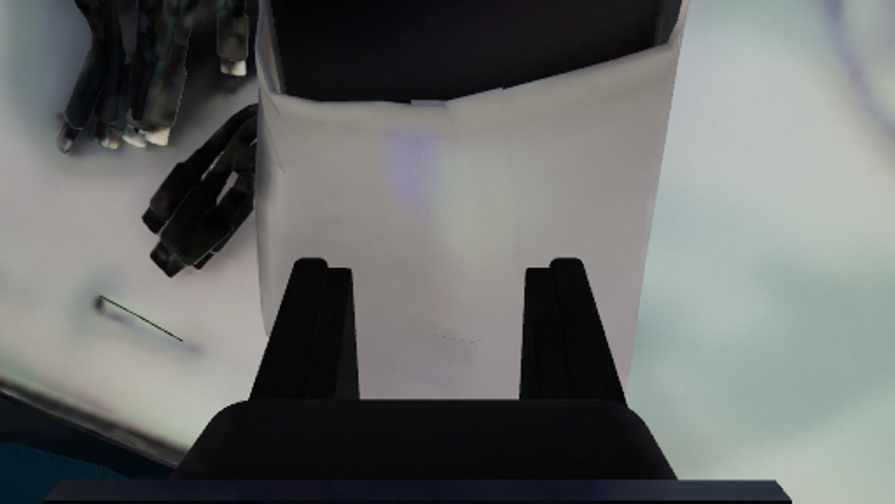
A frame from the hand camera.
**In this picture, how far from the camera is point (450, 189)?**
About 185 mm.

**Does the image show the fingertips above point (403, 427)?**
Yes.

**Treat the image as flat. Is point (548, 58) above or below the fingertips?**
Point (548, 58) appears above the fingertips in the image.

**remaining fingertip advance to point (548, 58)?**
About 60 mm along the axis.

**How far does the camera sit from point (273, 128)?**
Estimated at 189 mm.

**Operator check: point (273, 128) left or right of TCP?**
Left, no doubt.

